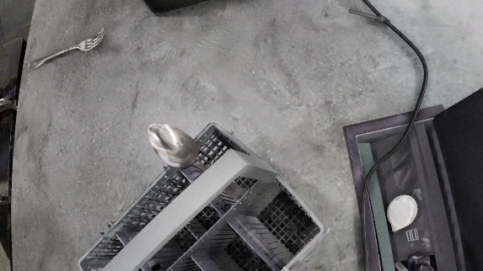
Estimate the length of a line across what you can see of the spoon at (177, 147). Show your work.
Actual size ≈ 3.5 cm
Endpoints: (164, 161), (190, 135)
Size in the image = √((190 - 164)² + (161 - 135)²) = 37 px
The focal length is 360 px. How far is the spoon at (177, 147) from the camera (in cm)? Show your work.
Distance = focal length · actual size / size in the image = 360 · 3.5 / 37 = 34.1 cm
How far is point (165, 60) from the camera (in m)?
0.53
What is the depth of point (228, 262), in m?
0.38
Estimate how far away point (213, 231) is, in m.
0.32
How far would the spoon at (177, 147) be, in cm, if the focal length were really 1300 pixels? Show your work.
Distance = focal length · actual size / size in the image = 1300 · 3.5 / 37 = 123.0 cm
